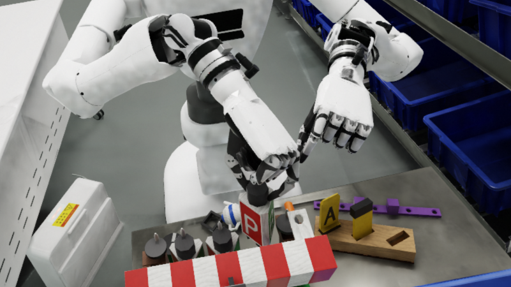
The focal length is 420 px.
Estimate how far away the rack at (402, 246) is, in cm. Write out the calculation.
True span ≈ 5.4 cm
Edges: (369, 256), (374, 223)
Apparent span = √((374 − 369)² + (256 − 223)²) = 33 px
Distance from the camera = focal length × true span / apparent span = 420 × 5.4 / 33 = 68.7 cm
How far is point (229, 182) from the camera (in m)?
1.26
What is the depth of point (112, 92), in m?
0.66
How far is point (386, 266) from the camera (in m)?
0.68
